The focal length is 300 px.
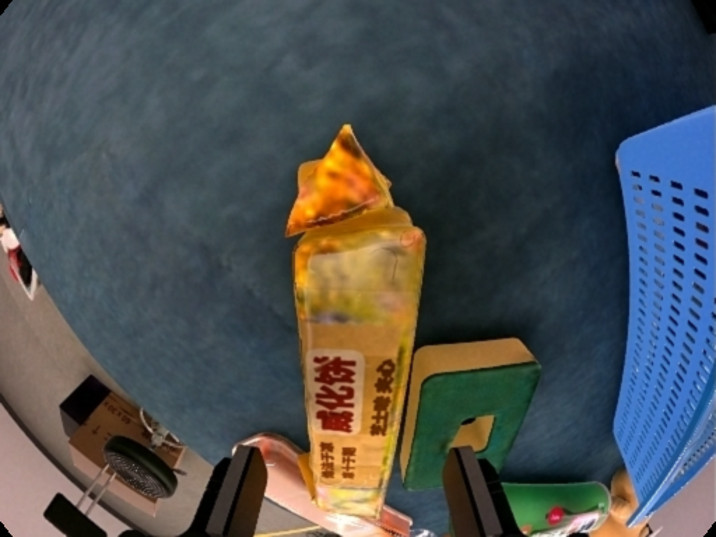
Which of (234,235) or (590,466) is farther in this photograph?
(590,466)

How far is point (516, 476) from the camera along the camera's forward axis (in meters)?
0.212

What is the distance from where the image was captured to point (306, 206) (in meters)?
0.082

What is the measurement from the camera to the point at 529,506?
0.541ft

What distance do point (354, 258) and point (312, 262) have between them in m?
0.012

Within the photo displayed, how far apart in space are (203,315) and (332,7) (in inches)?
6.93

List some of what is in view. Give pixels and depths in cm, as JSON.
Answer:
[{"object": "stool", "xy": [161, 485], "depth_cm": 68.2}, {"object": "blue basket", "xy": [676, 157], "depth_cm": 7.1}, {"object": "yellow biscuit pack", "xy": [374, 238], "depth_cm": 8.1}]

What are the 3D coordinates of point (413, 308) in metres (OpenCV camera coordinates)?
(0.016, 0.012, 0.087)

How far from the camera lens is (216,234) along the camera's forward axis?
5.54 inches

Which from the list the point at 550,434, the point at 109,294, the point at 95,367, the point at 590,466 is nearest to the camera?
the point at 109,294

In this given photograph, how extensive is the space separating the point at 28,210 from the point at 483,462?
12.73 inches

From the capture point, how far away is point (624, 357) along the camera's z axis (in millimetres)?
172

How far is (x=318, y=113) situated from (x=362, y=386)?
115 mm

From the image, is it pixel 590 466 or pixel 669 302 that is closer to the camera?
pixel 669 302

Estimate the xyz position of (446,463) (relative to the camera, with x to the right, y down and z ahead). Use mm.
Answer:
(32, 70, 90)

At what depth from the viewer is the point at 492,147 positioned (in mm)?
128

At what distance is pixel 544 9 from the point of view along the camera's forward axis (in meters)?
0.100

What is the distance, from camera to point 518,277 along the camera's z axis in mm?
149
